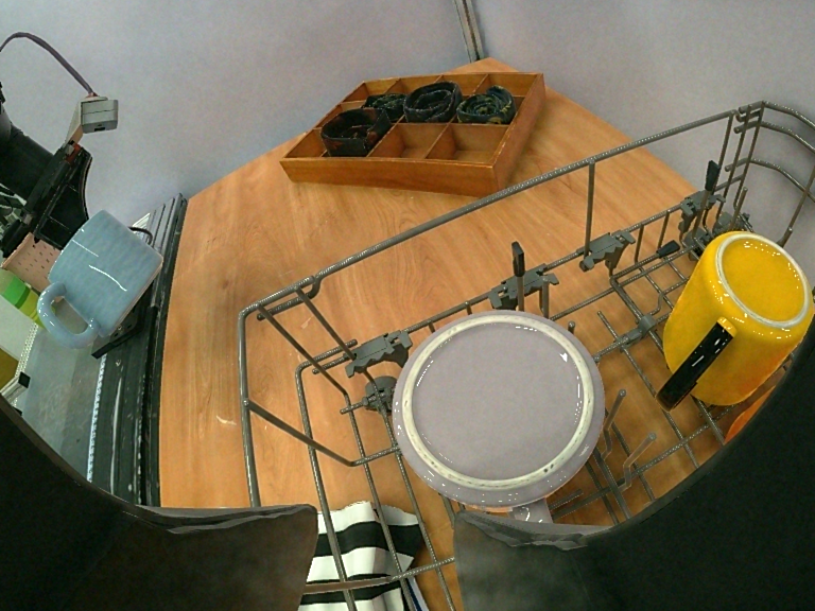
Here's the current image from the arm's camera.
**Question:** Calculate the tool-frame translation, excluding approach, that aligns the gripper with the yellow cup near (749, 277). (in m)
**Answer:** The alignment correction needed for the yellow cup near (749, 277) in the tool frame is 0.202 m right and 0.046 m up.

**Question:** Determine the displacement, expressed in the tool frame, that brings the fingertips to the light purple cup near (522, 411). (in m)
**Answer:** In the gripper frame, the offset from the fingertips to the light purple cup near (522, 411) is 0.058 m right, 0.017 m down and 0.073 m forward.

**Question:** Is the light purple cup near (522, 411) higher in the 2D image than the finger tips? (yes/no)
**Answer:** Yes.

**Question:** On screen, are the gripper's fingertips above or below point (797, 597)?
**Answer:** In the photo, the gripper's fingertips are above point (797, 597).

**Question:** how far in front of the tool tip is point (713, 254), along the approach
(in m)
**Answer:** The forward offset of point (713, 254) from the gripper's fingertips along the approach axis is 0.103 m.

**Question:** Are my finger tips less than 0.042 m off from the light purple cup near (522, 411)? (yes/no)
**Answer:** no

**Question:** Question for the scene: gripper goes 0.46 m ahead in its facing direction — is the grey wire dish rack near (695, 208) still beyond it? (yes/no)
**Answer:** no

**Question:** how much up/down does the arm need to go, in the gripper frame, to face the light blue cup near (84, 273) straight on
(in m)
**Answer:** To line the gripper up with the light blue cup near (84, 273) in its own frame, it must move 0.031 m up.

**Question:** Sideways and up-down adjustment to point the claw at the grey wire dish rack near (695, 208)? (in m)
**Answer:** Centering the claw on the grey wire dish rack near (695, 208) means moving it 0.243 m right and 0.081 m up.

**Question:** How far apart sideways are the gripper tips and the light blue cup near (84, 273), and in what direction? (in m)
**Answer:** To line the gripper up with the light blue cup near (84, 273), it needs to move 0.275 m left.

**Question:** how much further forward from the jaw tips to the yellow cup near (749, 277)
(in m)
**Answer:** In the pointing direction, the distance still to close between the jaws and the yellow cup near (749, 277) is 0.087 m.

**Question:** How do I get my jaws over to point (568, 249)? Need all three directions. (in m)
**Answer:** Expressed in the hand's own frame, the displacement to point (568, 249) is 0.166 m right, 0.026 m up and 0.293 m forward.

